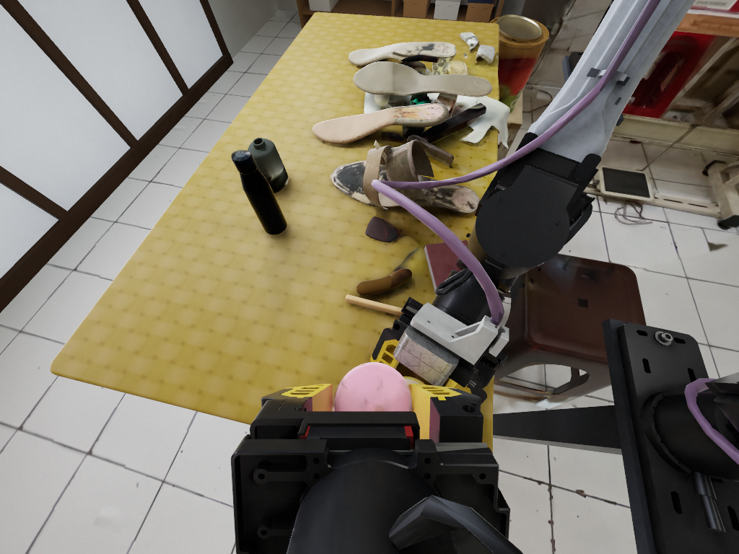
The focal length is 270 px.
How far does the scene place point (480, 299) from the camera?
24.7 cm

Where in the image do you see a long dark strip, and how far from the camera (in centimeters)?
(457,125), 48.0 centimeters

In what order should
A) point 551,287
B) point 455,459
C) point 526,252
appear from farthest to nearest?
point 551,287
point 526,252
point 455,459

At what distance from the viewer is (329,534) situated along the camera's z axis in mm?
75

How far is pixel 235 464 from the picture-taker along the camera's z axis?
0.10m

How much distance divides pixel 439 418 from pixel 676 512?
26.8 centimetres

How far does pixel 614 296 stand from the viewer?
65.4 centimetres

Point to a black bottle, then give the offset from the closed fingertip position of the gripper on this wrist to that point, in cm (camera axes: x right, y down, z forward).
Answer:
[262, 200], offset (-13.6, -18.1, 14.3)

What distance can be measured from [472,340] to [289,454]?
13.0 cm

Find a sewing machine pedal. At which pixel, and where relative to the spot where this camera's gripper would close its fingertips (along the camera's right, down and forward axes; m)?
(639, 185), offset (1.320, -0.532, 1.130)

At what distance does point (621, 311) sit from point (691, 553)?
1.861 feet

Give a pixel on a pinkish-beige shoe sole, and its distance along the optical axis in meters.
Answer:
(359, 130), 0.476 meters

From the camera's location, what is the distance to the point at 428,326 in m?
0.20

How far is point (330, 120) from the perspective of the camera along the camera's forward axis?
50.6 centimetres

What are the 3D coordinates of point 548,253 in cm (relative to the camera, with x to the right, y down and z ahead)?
(11.4, -1.5, 17.4)

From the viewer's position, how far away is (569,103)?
0.730 feet

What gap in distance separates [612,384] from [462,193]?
0.29 m

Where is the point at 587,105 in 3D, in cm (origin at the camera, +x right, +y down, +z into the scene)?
(16.9, -13.3, 21.0)

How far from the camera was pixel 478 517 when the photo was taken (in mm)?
63

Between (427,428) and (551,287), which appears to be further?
(551,287)

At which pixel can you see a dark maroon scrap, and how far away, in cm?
[388, 232], 38.9 cm

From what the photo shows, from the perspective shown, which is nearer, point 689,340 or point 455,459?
point 455,459

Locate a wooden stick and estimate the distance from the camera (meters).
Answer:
[369,303], 0.331 meters
